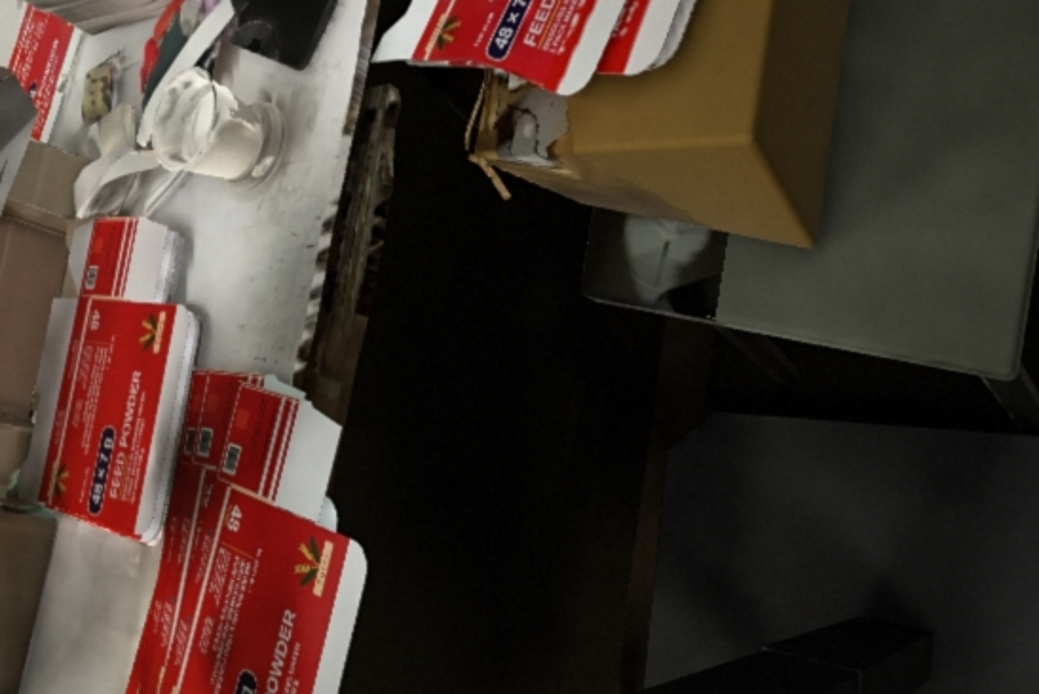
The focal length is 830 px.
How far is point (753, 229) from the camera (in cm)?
70.2
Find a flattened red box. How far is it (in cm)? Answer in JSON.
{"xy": [295, 586], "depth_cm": 65.1}
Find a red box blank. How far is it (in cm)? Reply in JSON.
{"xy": [99, 381], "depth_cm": 86.1}
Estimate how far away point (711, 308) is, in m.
0.750
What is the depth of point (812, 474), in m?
1.045
